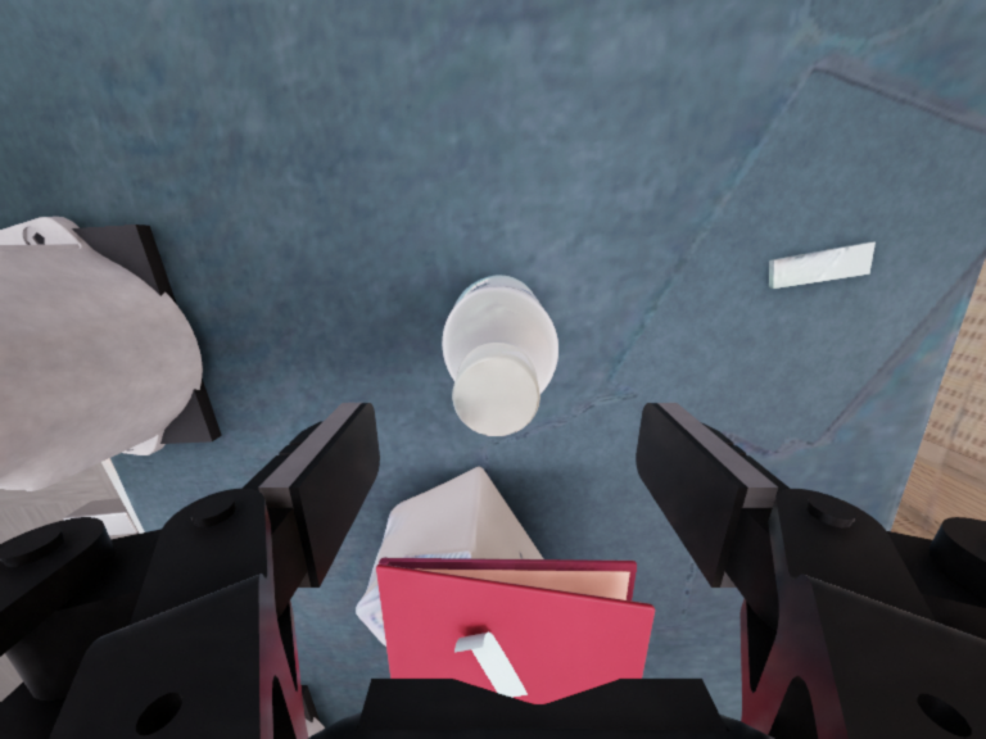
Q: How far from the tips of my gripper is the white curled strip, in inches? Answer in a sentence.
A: The white curled strip sits 6.7 in from the gripper's fingertips.
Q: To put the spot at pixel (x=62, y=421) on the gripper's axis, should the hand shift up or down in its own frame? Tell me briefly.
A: Go down.
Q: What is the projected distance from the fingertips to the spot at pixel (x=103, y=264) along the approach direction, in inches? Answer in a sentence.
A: The along-axis distance from the fingertips to the spot at pixel (x=103, y=264) works out to 6.7 in.
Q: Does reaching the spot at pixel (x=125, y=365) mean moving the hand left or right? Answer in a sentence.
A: Relative to the gripper, the spot at pixel (x=125, y=365) is on the left.
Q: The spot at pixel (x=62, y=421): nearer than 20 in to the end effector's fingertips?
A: yes
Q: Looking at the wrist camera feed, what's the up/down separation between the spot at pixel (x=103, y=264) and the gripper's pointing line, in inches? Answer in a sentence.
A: To line the gripper up with the spot at pixel (x=103, y=264) in its own frame, it must move 1.4 in up.
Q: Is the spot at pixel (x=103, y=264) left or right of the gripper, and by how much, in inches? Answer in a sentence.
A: I need to move sideways to line up with the spot at pixel (x=103, y=264), and the move is 10.8 in left.
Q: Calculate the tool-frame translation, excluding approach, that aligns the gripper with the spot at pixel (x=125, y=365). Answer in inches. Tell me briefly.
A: Move the gripper 9.7 in left and 1.0 in down.
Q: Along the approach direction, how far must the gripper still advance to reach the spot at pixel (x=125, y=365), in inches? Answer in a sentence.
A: The along-axis distance from the fingertips to the spot at pixel (x=125, y=365) works out to 5.3 in.
